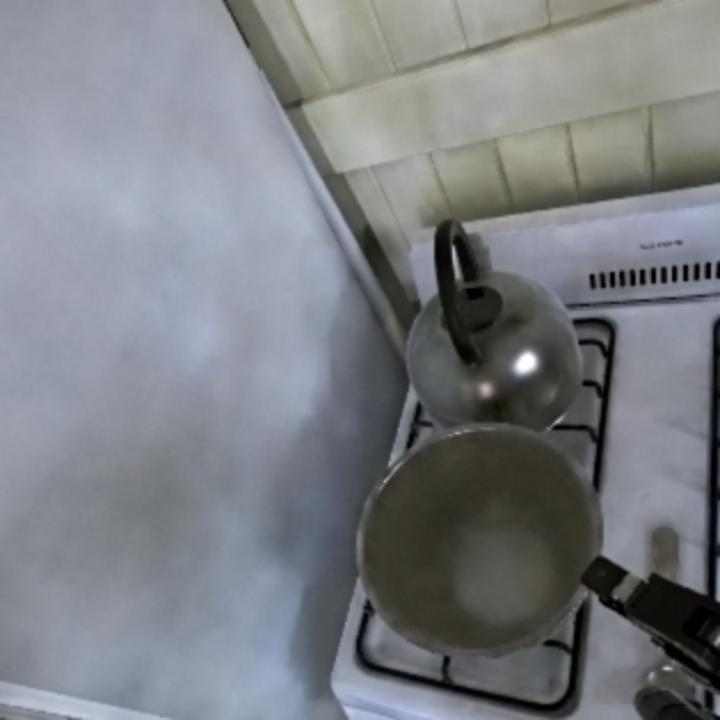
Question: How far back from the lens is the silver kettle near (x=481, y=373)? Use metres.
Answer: 0.613 m

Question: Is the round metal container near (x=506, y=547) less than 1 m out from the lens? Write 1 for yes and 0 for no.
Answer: 1

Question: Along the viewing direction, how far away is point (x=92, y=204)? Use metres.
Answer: 0.491 m

